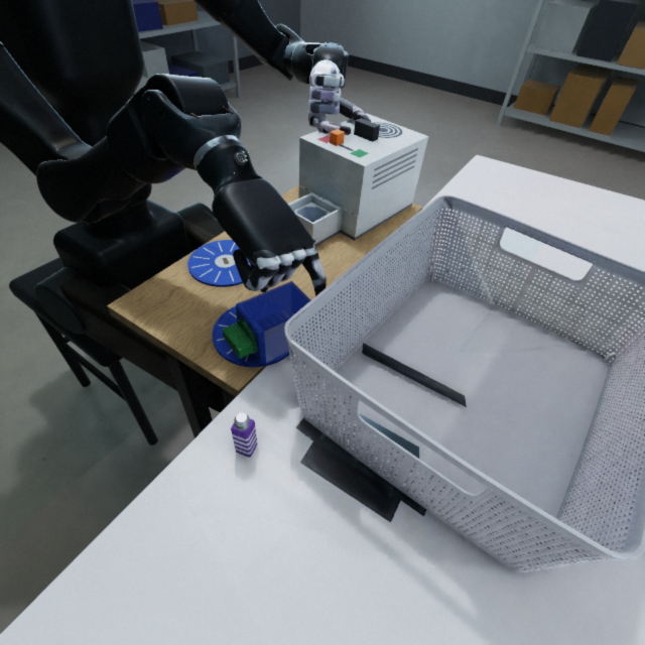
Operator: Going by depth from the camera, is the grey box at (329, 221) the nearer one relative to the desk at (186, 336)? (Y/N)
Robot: N
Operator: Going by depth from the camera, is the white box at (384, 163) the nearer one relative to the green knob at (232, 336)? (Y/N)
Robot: N
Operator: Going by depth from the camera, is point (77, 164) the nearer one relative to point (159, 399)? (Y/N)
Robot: Y
